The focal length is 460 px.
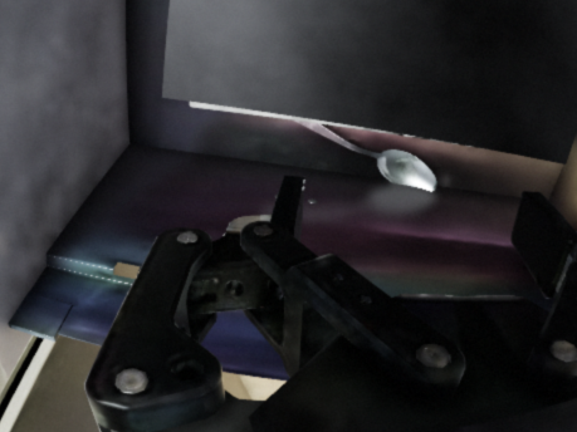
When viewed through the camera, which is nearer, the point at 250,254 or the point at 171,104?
the point at 250,254

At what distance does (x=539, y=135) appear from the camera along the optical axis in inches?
11.05

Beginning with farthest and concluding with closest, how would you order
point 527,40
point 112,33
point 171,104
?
1. point 171,104
2. point 112,33
3. point 527,40

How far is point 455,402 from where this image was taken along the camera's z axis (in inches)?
2.74

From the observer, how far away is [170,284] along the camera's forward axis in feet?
0.31

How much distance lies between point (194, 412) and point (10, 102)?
0.22 m

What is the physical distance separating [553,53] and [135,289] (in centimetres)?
29.0

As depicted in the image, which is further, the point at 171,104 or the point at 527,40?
the point at 171,104

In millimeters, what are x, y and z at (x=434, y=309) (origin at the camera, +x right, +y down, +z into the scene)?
(31, 20, 93)

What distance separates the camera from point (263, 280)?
0.381 feet

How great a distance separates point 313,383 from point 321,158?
1.149 feet

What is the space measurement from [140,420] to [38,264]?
25.7cm

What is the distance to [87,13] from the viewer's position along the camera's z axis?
280mm

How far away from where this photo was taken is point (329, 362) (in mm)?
80

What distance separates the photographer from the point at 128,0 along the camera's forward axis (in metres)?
0.34

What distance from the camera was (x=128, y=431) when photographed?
6.8cm

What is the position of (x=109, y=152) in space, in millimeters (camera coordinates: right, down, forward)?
(-157, -53, 377)
